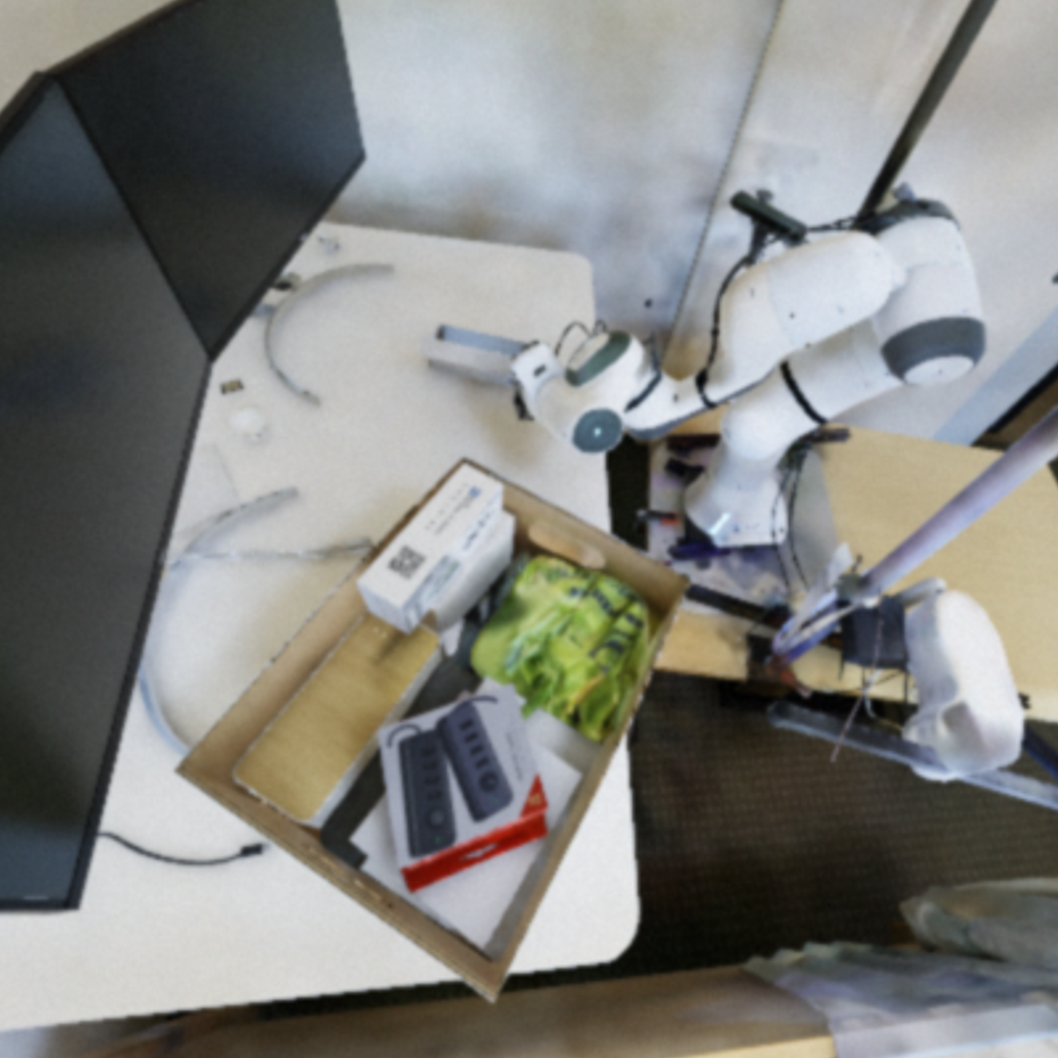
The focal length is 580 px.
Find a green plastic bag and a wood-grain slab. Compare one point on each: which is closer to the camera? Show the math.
Green plastic bag: at (551, 622), depth ≈ 70.4 cm
Wood-grain slab: at (302, 741), depth ≈ 57.5 cm
Comparison: 57.5 < 70.4
Answer: wood-grain slab
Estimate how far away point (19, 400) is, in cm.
45.0
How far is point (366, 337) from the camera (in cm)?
115.4
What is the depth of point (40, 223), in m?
0.492
